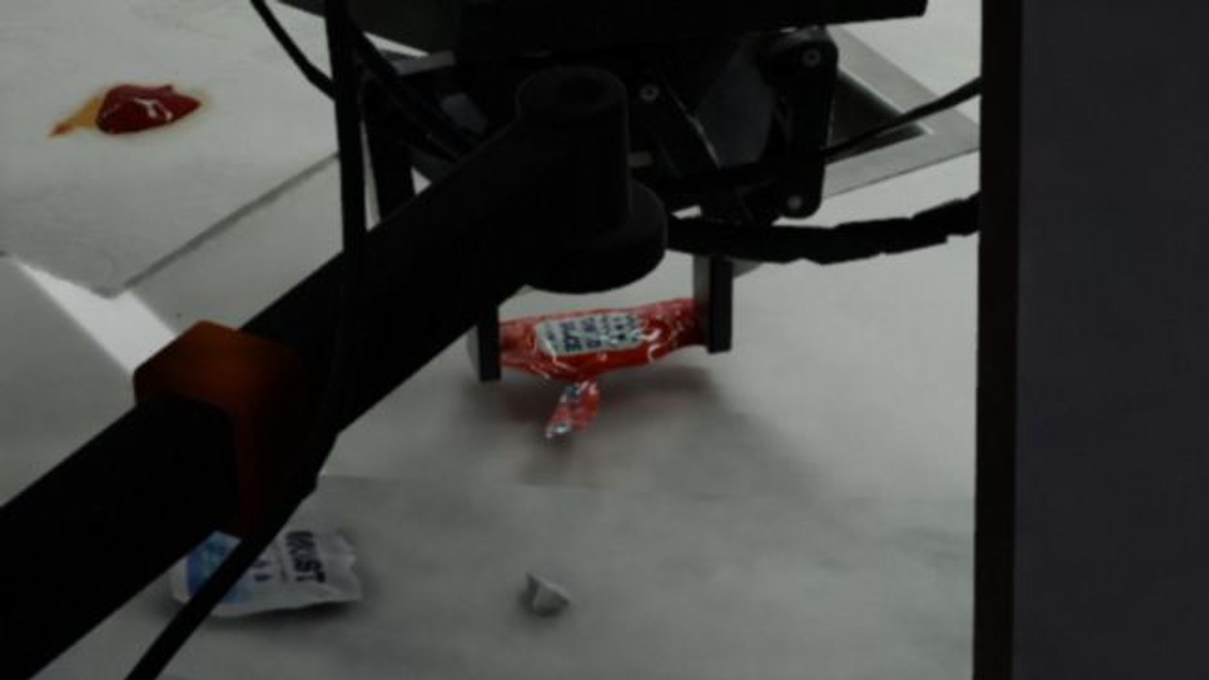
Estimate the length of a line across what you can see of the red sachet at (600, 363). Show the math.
Real size: about 5.2 cm
Edges: (543, 376), (705, 340)
Apparent size = sqrt((705 - 543)^2 + (376 - 340)^2) = 166 px
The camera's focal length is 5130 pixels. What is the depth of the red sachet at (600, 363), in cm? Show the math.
Depth = focal length * real size / apparent size = 5130 * 5.2 / 166 = 160.7 cm
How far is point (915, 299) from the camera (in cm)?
159.5
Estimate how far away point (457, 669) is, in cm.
142.6
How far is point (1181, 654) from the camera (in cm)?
85.4
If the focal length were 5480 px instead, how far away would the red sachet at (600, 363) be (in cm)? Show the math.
Depth = focal length * real size / apparent size = 5480 * 5.2 / 166 = 171.7 cm
